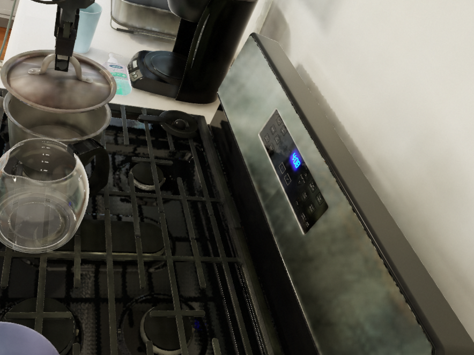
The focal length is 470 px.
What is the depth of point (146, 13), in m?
1.405
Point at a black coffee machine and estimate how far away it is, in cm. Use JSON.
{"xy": [188, 73], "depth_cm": 122.1}
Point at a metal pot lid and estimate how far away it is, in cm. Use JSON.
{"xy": [27, 84], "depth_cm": 79.0}
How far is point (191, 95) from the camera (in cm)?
126.2
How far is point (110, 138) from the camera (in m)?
1.080
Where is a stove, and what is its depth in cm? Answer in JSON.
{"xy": [221, 180], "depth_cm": 101.0}
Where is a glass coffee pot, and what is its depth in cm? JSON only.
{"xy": [32, 218], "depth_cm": 67.3}
